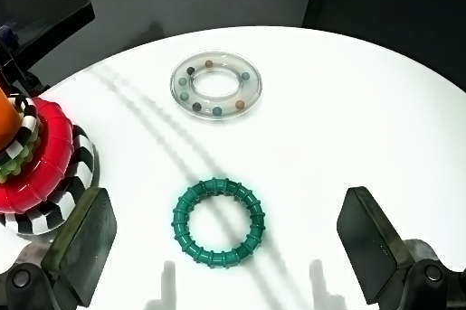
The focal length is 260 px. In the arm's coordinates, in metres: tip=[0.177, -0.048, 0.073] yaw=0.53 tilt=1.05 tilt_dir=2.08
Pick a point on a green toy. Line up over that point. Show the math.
Green toy: pixel (257, 215)
Spot straight below the gripper: (219, 235)
Gap right in the picture ≈ 0.024 m
Gap up in the picture ≈ 0.010 m
Picture right, in the arm's axes = (cos(yaw), sin(yaw)) = (cos(0.53), sin(0.53)) = (0.863, 0.506)
Picture up, in the arm's axes = (-sin(yaw), cos(yaw)) = (-0.506, 0.863)
Move = gap right × picture right + gap up × picture up = 0.024 × (0.863, 0.506) + 0.010 × (-0.506, 0.863) = (0.016, 0.021) m
New position = tip + move = (0.177, -0.048) + (0.016, 0.021) = (0.193, -0.027) m
Distance to move = √(0.016² + 0.021²) = 0.026 m
Lined up to begin with (within 0.02 m)? 0.026 ≥ 0.02, so no
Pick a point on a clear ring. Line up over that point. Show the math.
Clear ring: pixel (181, 87)
Spot straight below the gripper: (219, 235)
Gap right in the picture ≈ -0.033 m
Gap up in the picture ≈ 0.114 m
Picture right, in the arm's axes = (cos(yaw), sin(yaw)) = (cos(0.53), sin(0.53)) = (0.863, 0.506)
Picture up, in the arm's axes = (-sin(yaw), cos(yaw)) = (-0.506, 0.863)
Move = gap right × picture right + gap up × picture up = -0.033 × (0.863, 0.506) + 0.114 × (-0.506, 0.863) = (-0.086, 0.082) m
New position = tip + move = (0.177, -0.048) + (-0.086, 0.082) = (0.091, 0.034) m
Distance to move = √((-0.086)² + 0.082²) = 0.119 m
Lined up to begin with (within 0.02 m)? 0.119 ≥ 0.02, so no
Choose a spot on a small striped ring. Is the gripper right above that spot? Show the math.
Small striped ring: pixel (14, 98)
Spot straight below the gripper: (219, 235)
Gap right in the picture ≈ -0.142 m
Gap up in the picture ≈ 0.059 m
Picture right, in the arm's axes = (cos(yaw), sin(yaw)) = (cos(0.53), sin(0.53)) = (0.863, 0.506)
Picture up, in the arm's axes = (-sin(yaw), cos(yaw)) = (-0.506, 0.863)
Move = gap right × picture right + gap up × picture up = -0.142 × (0.863, 0.506) + 0.059 × (-0.506, 0.863) = (-0.152, -0.021) m
New position = tip + move = (0.177, -0.048) + (-0.152, -0.021) = (0.025, -0.069) m
Distance to move = √((-0.152)² + (-0.021)²) = 0.153 m
Lined up (within 0.02 m)? 0.153 ≥ 0.02, so no
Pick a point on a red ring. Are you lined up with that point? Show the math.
Red ring: pixel (37, 174)
Spot straight below the gripper: (219, 235)
Gap right in the picture ≈ -0.114 m
Gap up in the picture ≈ 0.016 m
Picture right, in the arm's axes = (cos(yaw), sin(yaw)) = (cos(0.53), sin(0.53)) = (0.863, 0.506)
Picture up, in the arm's axes = (-sin(yaw), cos(yaw)) = (-0.506, 0.863)
Move = gap right × picture right + gap up × picture up = -0.114 × (0.863, 0.506) + 0.016 × (-0.506, 0.863) = (-0.106, -0.044) m
New position = tip + move = (0.177, -0.048) + (-0.106, -0.044) = (0.071, -0.092) m
Distance to move = √((-0.106)² + (-0.044)²) = 0.115 m
Lined up (within 0.02 m)? 0.115 ≥ 0.02, so no
